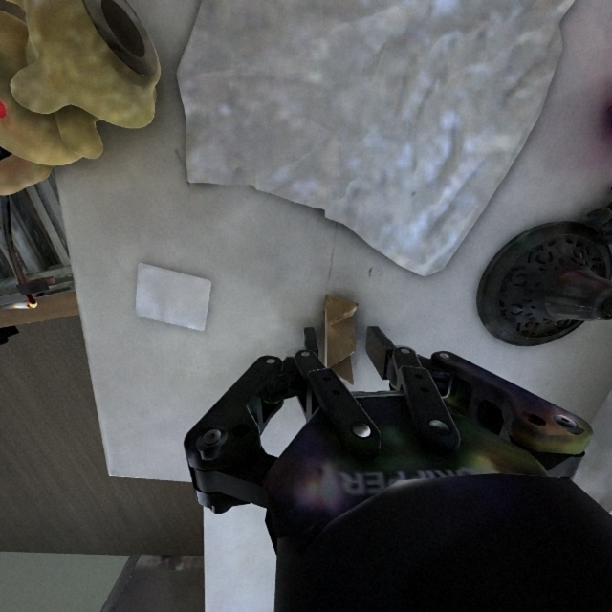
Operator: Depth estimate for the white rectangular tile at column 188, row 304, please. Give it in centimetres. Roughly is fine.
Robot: 17
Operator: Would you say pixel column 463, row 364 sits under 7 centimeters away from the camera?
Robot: no
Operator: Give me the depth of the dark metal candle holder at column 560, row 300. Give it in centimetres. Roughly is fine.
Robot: 15
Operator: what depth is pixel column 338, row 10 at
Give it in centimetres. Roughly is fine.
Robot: 12
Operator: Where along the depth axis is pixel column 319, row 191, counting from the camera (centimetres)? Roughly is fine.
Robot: 15
